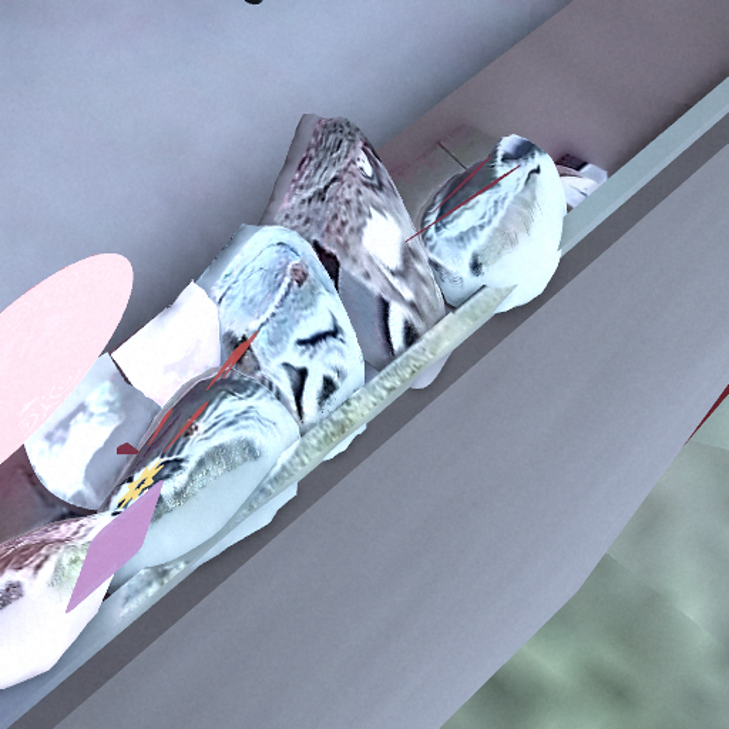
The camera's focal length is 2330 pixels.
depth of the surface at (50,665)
2.36 m
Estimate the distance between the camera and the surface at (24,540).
2.42 m
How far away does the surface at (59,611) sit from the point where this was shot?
2.35 m
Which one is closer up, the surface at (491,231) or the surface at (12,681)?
the surface at (12,681)
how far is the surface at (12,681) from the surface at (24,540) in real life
0.16 m
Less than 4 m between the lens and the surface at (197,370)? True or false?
true
